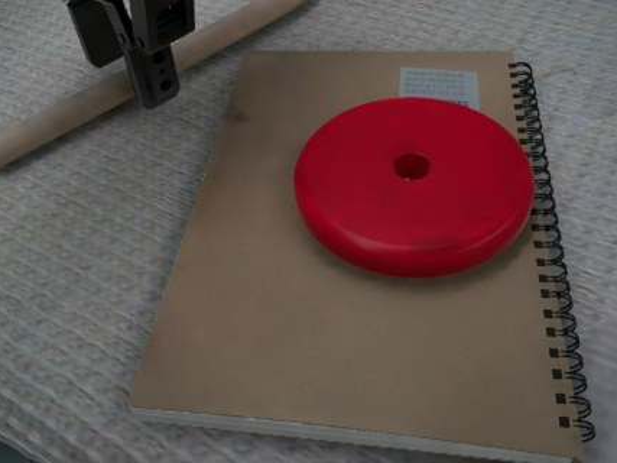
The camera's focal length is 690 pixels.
Depth of the plain wooden drumstick at (46, 119) from the viewer? Round it. Write numbers in words.
=> thirty-four centimetres
distance from camera to point (481, 277)? Round it. Write numbers in words.
=> twenty-six centimetres
depth of the red round disc at (425, 222)
Round it. Write numbers in words.
=> twenty-six centimetres
What's the distance to point (6, 304) from the camera position? Round it. Write numbers in words.
=> twenty-eight centimetres
